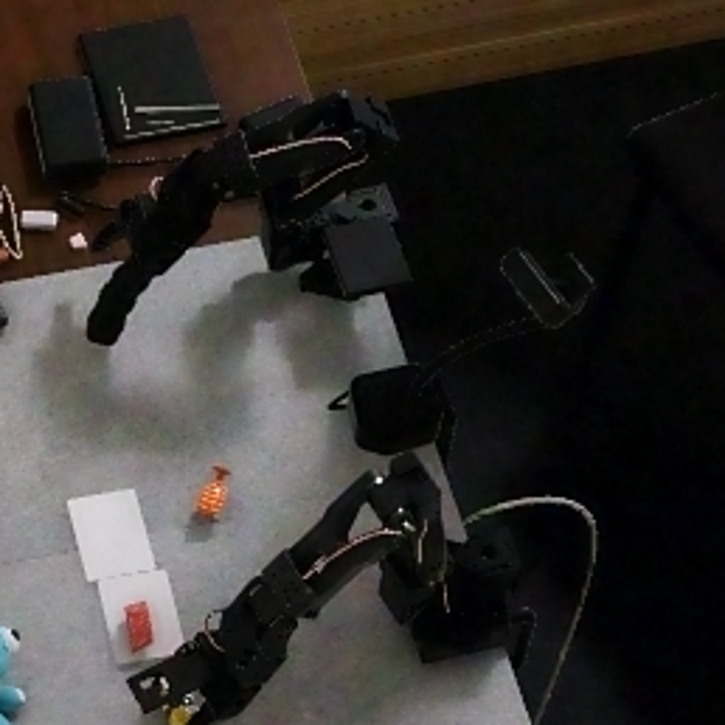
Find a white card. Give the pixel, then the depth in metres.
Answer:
(113, 594), 2.704 metres

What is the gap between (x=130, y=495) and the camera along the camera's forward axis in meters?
2.77

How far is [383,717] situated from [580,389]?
3.792ft

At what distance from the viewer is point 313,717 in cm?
265.4

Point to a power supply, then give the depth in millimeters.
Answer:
[71,99], 2991 millimeters

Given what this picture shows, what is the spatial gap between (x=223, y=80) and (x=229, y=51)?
0.04 m

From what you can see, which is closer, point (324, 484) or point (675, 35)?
point (324, 484)

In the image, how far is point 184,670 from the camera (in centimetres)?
255.6

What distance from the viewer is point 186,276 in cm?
291.2

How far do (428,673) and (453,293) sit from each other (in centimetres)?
118.8

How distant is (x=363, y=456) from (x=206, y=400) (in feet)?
0.51

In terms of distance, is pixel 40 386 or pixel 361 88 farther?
pixel 361 88

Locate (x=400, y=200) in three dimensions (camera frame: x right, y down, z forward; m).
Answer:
(0.048, -0.205, 3.897)

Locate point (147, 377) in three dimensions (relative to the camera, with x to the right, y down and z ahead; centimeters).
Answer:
(-19.9, 1.4, 284.2)

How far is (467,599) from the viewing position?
269.4cm

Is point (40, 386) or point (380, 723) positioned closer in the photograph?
point (380, 723)

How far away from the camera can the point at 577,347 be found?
12.435 feet

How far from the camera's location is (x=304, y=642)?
269.6cm

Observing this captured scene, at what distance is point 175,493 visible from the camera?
2.77 m
